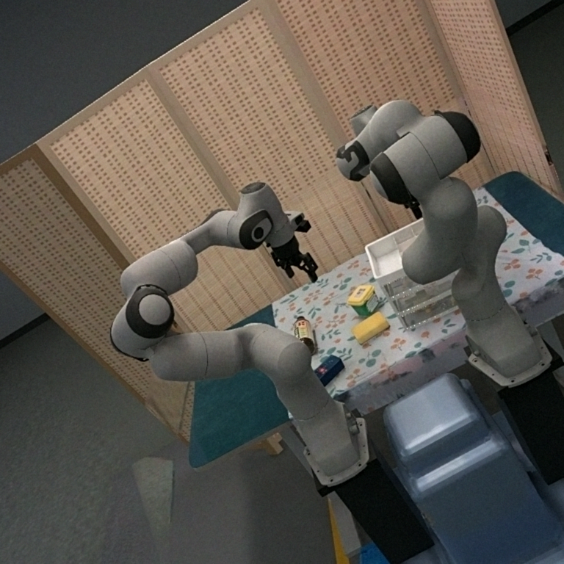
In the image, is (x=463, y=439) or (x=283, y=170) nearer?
(x=463, y=439)

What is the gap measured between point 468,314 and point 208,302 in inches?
51.88

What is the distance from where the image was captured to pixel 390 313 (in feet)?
6.634

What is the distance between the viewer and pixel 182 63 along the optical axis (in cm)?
229.1

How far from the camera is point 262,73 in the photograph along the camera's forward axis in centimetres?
230.6

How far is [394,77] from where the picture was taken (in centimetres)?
236.6

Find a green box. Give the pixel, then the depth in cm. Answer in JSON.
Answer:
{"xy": [362, 311], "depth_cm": 206.4}

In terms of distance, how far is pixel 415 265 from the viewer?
56.41 inches

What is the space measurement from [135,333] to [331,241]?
146.3cm

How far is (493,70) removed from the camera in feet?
6.773

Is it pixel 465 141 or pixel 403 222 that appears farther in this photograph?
pixel 403 222

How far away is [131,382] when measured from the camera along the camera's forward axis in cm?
285.0

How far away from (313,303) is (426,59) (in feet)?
3.332

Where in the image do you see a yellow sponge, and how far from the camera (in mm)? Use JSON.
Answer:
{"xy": [367, 331], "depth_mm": 1952}

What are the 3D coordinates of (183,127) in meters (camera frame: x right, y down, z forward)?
(-0.378, -0.596, 2.404)

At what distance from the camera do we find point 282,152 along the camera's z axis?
2.456 metres

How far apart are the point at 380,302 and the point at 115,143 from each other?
1129 mm

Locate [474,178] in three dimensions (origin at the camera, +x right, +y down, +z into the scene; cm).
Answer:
(80.2, -43.2, 259.4)

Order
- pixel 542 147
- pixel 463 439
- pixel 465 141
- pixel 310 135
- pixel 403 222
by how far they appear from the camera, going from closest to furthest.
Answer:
pixel 465 141
pixel 463 439
pixel 542 147
pixel 310 135
pixel 403 222
